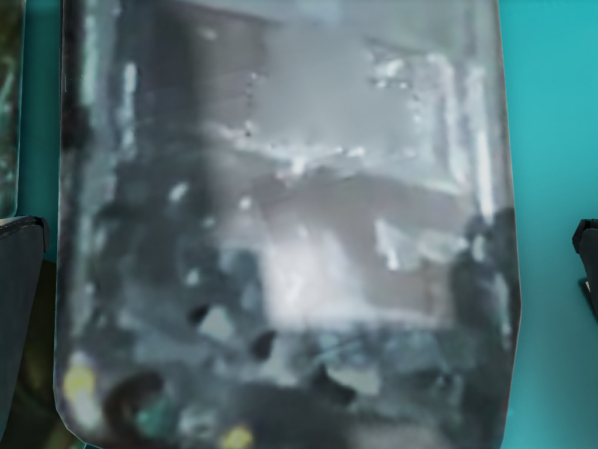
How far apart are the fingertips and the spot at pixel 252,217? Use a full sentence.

The separation between the fingertips and the spot at pixel 252,217 measures 0.015m.

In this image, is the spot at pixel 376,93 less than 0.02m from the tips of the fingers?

Nope

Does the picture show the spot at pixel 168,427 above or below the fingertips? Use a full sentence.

In the picture, the spot at pixel 168,427 is below the fingertips.

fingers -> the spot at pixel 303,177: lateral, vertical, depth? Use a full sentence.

To bring the fingertips to the spot at pixel 303,177, the gripper must move 0.001m to the left, 0.000m up and 0.016m forward.

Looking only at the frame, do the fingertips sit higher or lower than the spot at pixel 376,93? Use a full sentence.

The fingertips are lower in the frame.

